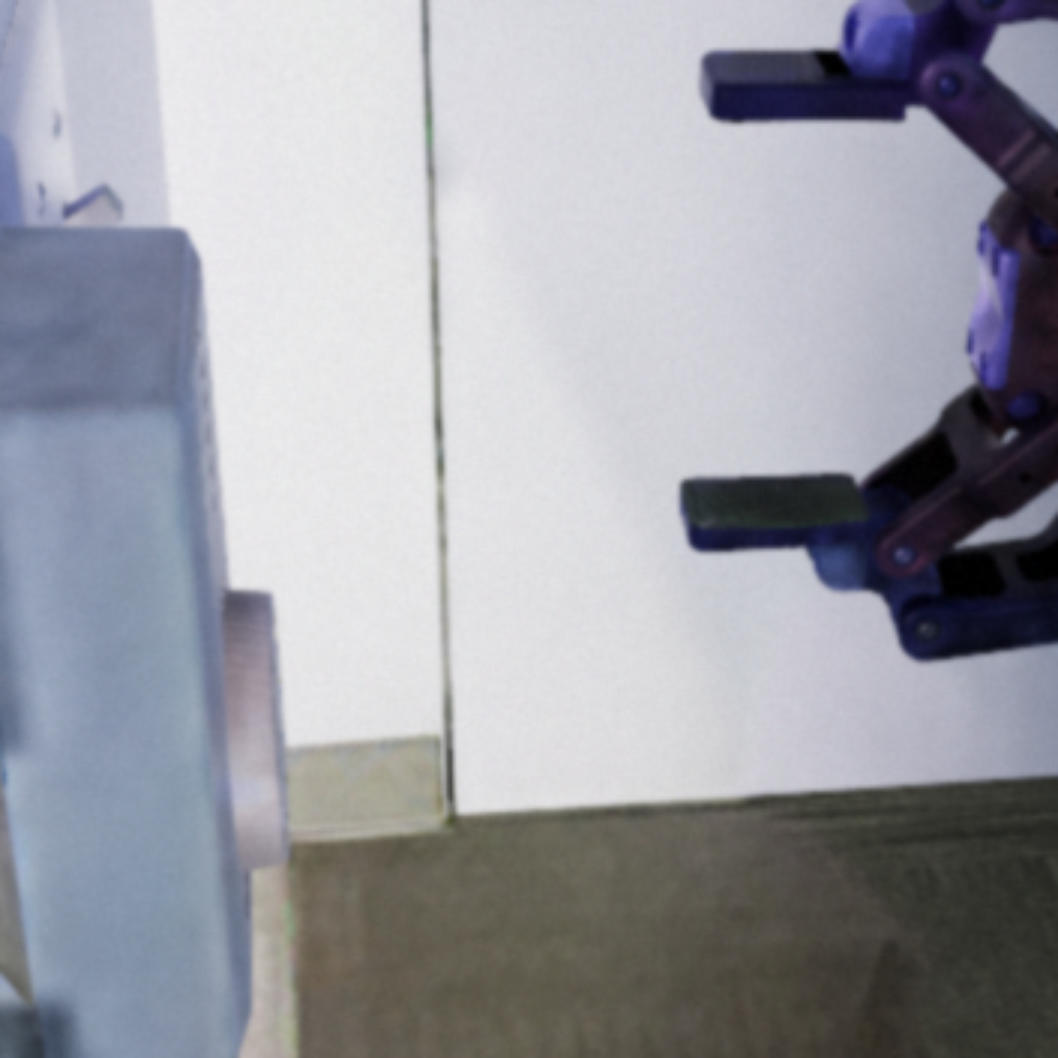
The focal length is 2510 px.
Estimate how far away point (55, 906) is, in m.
0.367
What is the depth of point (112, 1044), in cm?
38.0
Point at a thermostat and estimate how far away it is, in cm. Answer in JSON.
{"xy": [94, 975], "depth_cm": 37.4}
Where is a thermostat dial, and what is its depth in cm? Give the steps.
Position in the image: (265, 729)
Endpoints: (247, 590), (263, 865)
Apparent size = √((263 − 247)² + (865 − 590)²) = 275 px
Actual size ≈ 4.3 cm
Distance = focal length × actual size / apparent size = 2510 × 4.3 / 275 = 39.2 cm
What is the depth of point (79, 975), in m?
0.374
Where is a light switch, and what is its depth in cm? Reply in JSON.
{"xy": [28, 148], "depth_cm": 48.3}
